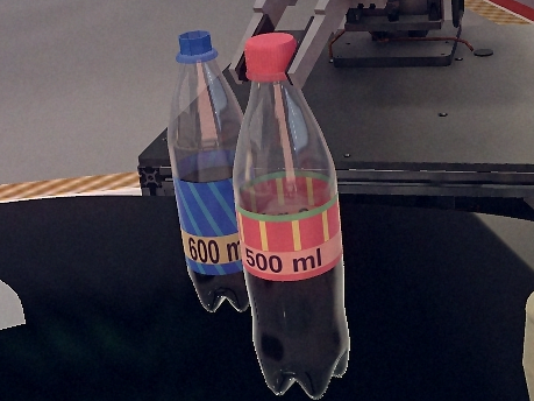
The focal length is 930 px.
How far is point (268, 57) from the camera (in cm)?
52.3
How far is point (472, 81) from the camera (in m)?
1.23
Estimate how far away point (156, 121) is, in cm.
232.3
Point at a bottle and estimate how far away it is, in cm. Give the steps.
Position in the image: (306, 248)
Edges: (239, 238), (340, 230)
Apparent size = sqrt((340 - 239)**2 + (238 - 230)**2) = 101 px
Actual size ~ 6.2 cm
Depth = focal length * actual size / apparent size = 930 * 6.2 / 101 = 57.1 cm
